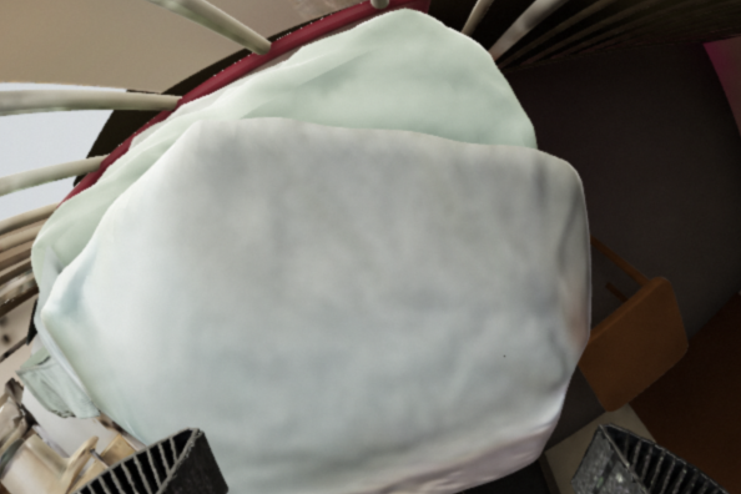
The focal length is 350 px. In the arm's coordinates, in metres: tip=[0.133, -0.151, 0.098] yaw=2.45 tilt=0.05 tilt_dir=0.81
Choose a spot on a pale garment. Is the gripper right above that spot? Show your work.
Pale garment: at (208, 308)
Where the gripper would land: (398, 313)
Offset right in the picture: about -0.104 m
Offset up in the picture: about 0.001 m
Picture right, in the arm's axes = (cos(yaw), sin(yaw)) = (cos(2.45), sin(2.45)) = (-0.770, 0.638)
Picture up, in the arm's axes = (-sin(yaw), cos(yaw)) = (-0.638, -0.770)
Move = offset right * picture right + offset up * picture up = -0.104 * (-0.770, 0.638) + 0.001 * (-0.638, -0.770) = (0.079, -0.067) m
New position = tip + move = (0.133, -0.151) + (0.079, -0.067) = (0.212, -0.218) m
Distance to move = sqrt(0.079^2 + (-0.067)^2) = 0.104 m
Lined up (within 0.02 m)? 0.104 >= 0.02, so no
